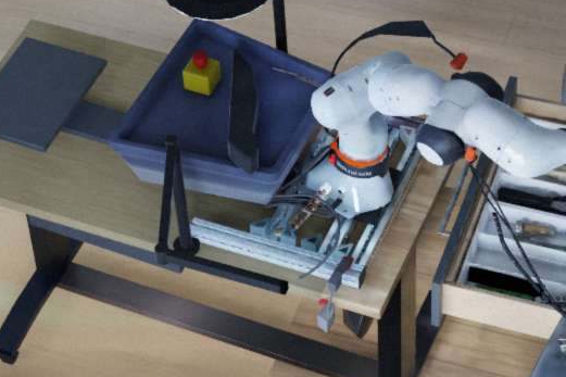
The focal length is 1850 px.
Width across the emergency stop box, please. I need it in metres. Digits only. 0.09
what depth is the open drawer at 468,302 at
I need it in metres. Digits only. 4.11
